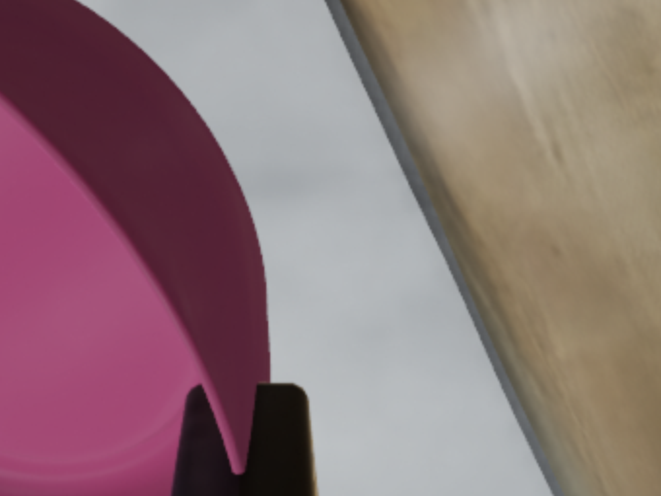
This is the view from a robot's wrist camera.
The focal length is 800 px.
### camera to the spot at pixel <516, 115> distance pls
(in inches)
6.7 inches from the camera.

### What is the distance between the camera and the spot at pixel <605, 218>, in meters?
Its depth is about 0.178 meters.

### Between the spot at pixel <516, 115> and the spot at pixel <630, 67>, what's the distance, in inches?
Around 0.9 inches, point to point.

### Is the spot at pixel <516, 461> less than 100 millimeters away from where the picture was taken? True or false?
False

